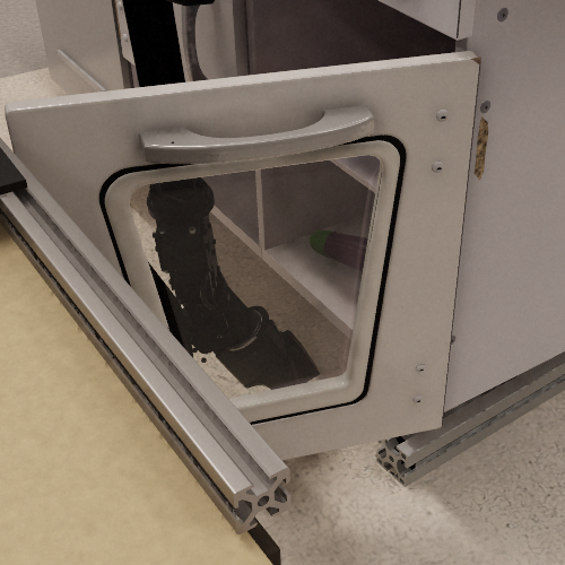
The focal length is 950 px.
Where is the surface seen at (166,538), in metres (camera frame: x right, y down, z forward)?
(-0.037, 0.081, 0.299)

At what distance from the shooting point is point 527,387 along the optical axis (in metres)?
0.83

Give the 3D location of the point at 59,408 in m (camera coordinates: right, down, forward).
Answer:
(-0.081, 0.046, 0.349)

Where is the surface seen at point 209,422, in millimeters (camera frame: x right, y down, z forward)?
(-25, 47, 321)

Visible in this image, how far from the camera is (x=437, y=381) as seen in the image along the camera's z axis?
0.67 m

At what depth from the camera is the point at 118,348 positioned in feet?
1.13

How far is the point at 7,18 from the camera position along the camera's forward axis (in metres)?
1.67

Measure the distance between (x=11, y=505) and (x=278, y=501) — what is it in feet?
0.29

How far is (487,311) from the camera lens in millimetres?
684

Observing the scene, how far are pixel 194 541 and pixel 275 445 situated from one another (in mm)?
377

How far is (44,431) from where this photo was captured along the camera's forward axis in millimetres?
340

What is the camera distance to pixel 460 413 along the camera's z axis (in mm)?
804

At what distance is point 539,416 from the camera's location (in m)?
0.85

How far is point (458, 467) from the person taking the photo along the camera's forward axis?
0.80 meters
